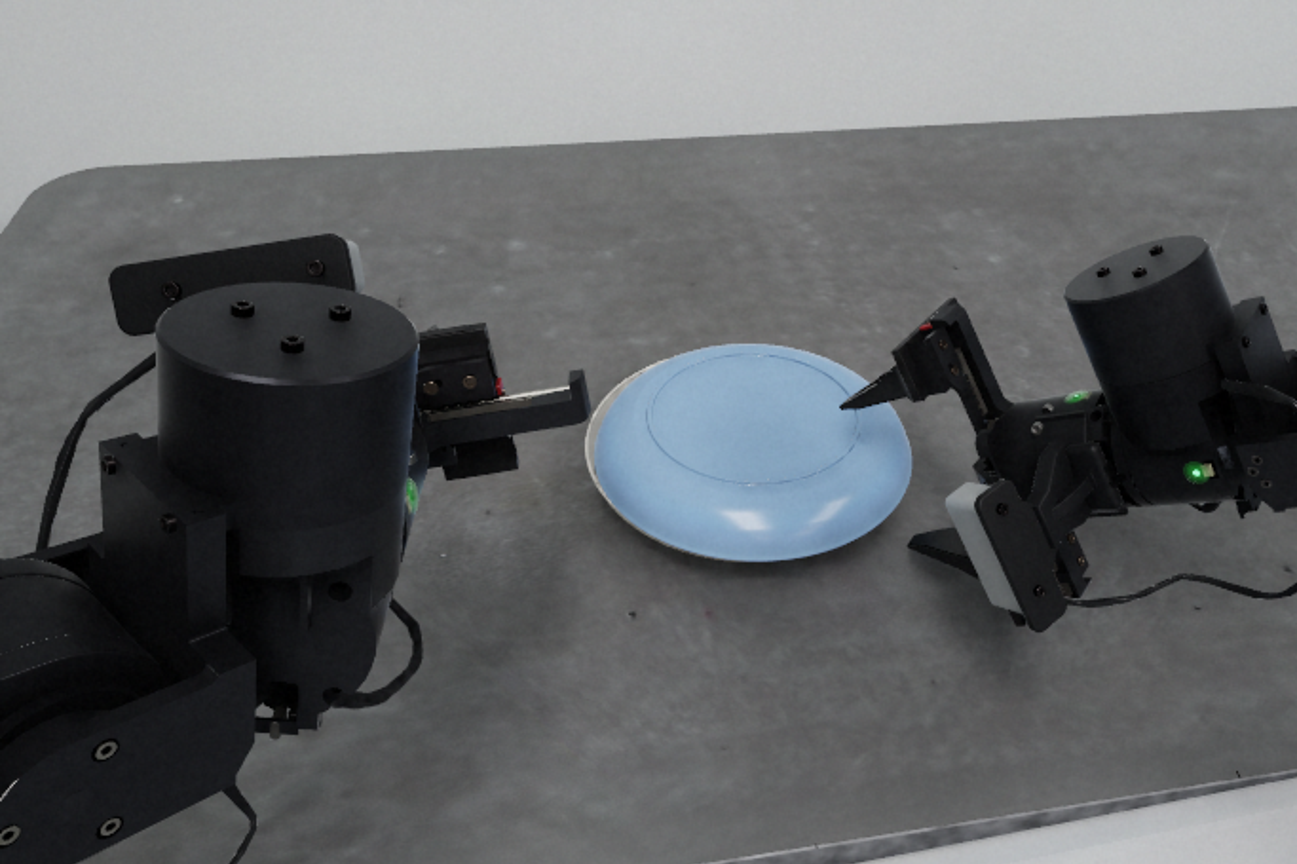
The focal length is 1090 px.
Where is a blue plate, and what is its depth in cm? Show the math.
Position in the image: (783, 485)
Edge pixels: (594, 452), (911, 452)
Apparent size = 911 − 594 = 317 px
True size ≈ 18.9 cm
Distance = focal length × true size / apparent size = 1090 × 18.9 / 317 = 65.0 cm
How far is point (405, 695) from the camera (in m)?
0.559
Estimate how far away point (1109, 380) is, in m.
0.470
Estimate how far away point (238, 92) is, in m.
1.009
